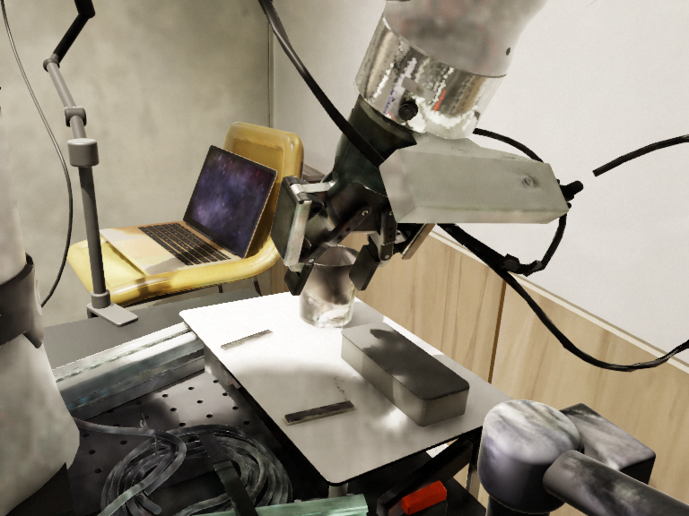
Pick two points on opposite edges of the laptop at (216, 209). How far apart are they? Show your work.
Actual span ~ 34.5 cm
Opposite edges: (139, 268), (271, 168)
Span in the image = sqrt((271 - 139)**2 + (268 - 168)**2) = 166 px
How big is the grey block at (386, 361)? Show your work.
Actual span ~ 13.3 cm
Opposite edges: (341, 329), (460, 416)
Span in the image = sqrt((460 - 341)**2 + (416 - 329)**2) = 147 px
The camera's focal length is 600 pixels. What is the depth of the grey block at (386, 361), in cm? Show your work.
Distance = focal length * actual span / span in the image = 600 * 13.3 / 147 = 54.3 cm
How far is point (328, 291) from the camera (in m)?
0.601
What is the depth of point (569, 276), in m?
0.795
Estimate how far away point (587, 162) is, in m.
0.742
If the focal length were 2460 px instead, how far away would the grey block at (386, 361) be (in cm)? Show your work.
Distance = focal length * actual span / span in the image = 2460 * 13.3 / 147 = 222.6 cm
